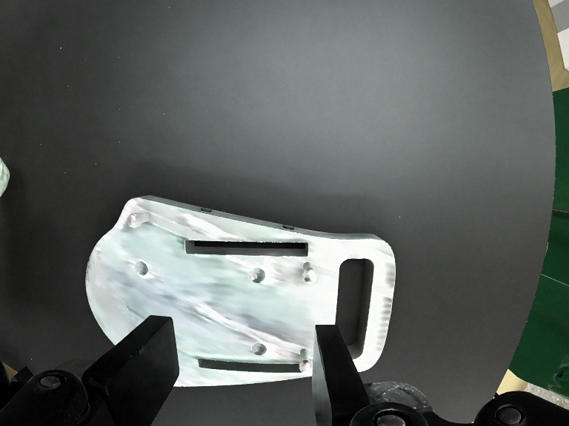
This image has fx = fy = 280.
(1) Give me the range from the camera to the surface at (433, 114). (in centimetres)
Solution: about 21.3 cm
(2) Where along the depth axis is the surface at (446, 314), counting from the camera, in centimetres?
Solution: about 23.7 cm
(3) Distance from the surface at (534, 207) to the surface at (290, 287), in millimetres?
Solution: about 287 mm
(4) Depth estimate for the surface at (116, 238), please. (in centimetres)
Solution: about 20.4 cm
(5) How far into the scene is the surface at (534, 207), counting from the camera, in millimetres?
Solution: about 223 mm
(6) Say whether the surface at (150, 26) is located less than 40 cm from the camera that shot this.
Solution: yep
